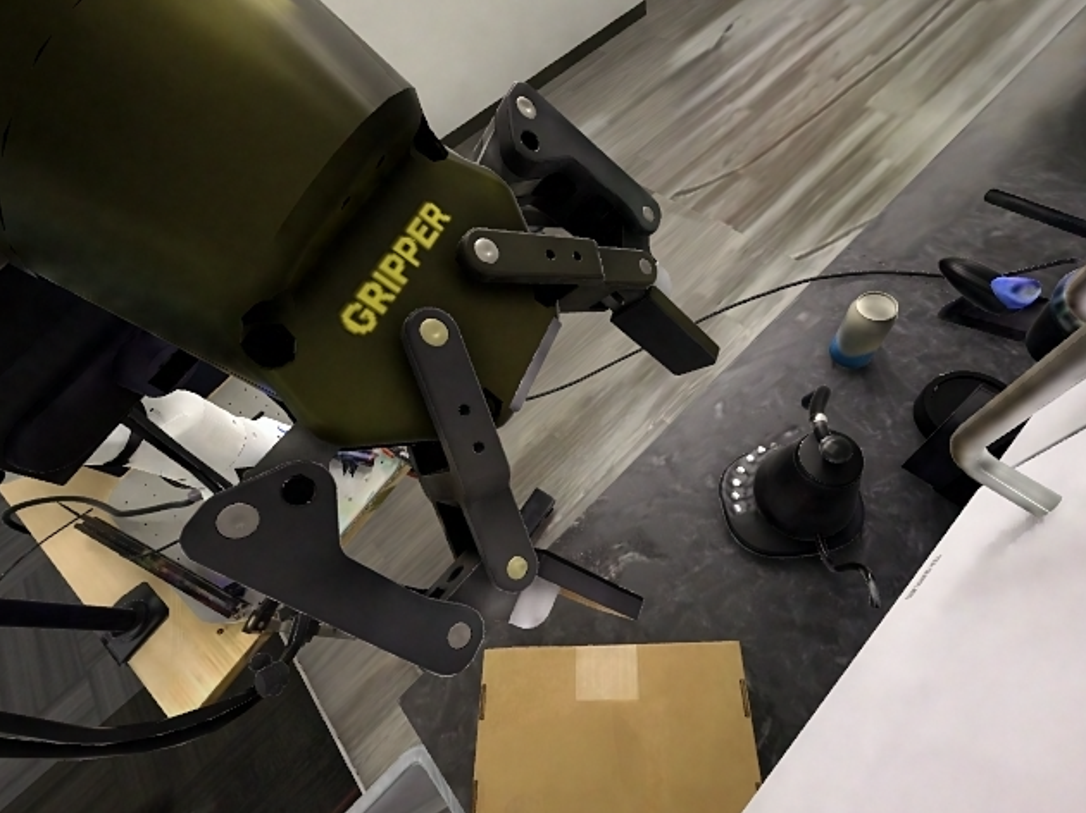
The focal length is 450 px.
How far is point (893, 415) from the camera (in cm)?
71.2
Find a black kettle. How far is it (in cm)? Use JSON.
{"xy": [783, 502], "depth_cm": 57.7}
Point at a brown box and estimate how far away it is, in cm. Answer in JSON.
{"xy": [580, 722], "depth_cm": 52.3}
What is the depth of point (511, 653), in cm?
56.9
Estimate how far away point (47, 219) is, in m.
0.07
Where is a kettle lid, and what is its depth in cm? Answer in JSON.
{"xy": [816, 464], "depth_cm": 52.2}
